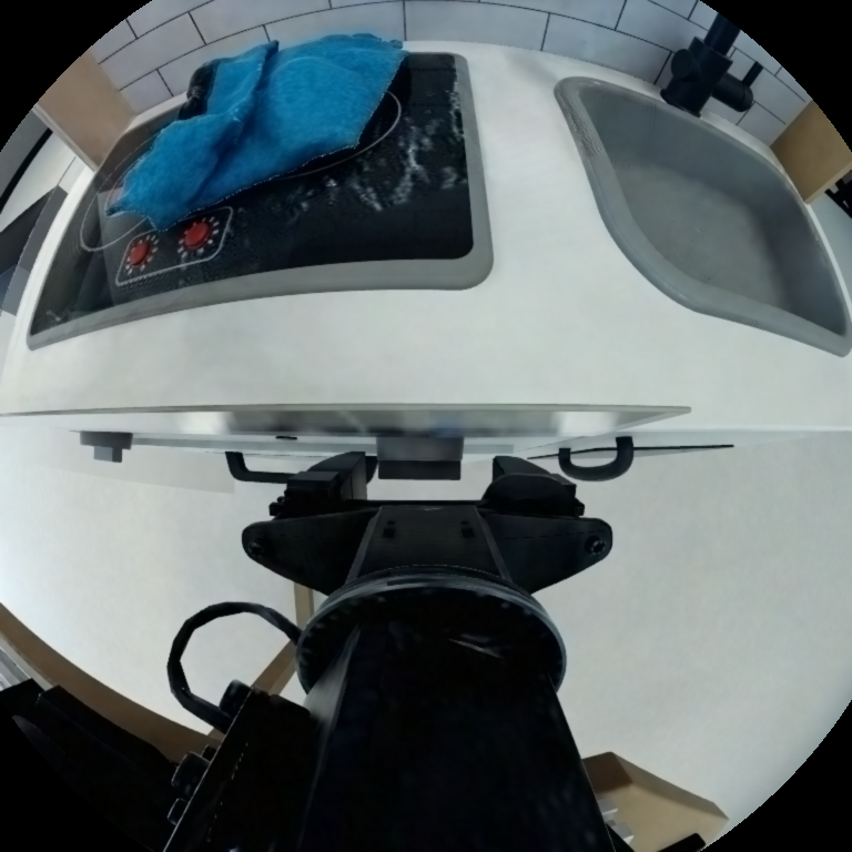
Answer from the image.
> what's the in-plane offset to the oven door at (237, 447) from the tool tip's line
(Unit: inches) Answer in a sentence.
Aiming the tool tip at the oven door at (237, 447) without moving forward requires 4.7 inches to the left and 0.1 inches up.
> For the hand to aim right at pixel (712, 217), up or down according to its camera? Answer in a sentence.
Going by the hand-eye camera, the hand must shift toward pixel (712, 217) up.
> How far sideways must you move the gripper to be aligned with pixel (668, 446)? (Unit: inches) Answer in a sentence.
The side-to-side move that centers the gripper on pixel (668, 446) is 7.6 inches to the right.
